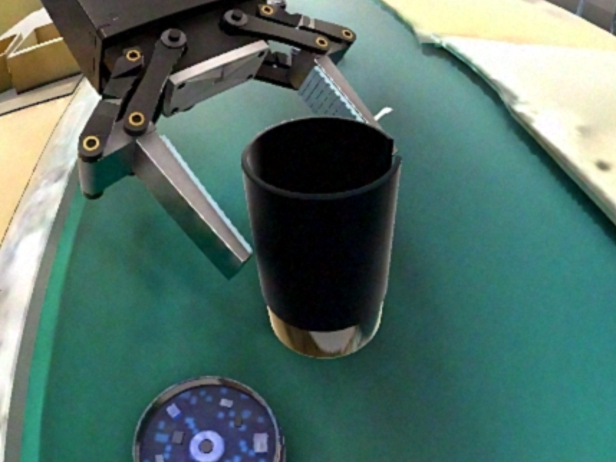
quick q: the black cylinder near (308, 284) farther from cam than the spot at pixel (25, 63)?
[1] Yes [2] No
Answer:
[2]
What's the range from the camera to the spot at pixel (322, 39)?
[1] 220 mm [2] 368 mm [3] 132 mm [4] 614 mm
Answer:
[1]
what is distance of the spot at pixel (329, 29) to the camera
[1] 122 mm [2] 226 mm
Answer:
[2]
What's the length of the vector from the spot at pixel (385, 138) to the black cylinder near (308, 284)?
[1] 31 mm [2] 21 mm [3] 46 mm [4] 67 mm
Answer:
[4]
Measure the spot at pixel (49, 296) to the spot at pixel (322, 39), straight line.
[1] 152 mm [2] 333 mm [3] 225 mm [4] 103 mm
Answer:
[3]
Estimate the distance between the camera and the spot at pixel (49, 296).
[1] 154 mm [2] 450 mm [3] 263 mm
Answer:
[3]
